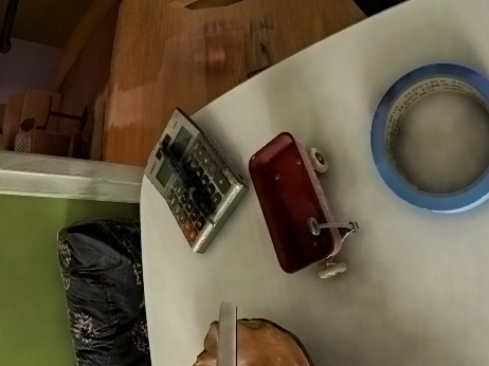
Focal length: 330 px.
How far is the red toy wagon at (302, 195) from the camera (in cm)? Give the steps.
Actual size: about 11.3 cm
Opposite edges: (281, 132), (329, 275)
Apparent size = sqrt((329 - 281)^2 + (275 - 132)^2) = 151 px
Distance = focal length * actual size / apparent size = 330 * 11.3 / 151 = 24.7 cm
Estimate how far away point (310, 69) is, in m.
0.275
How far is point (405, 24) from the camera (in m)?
0.208
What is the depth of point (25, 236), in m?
0.793
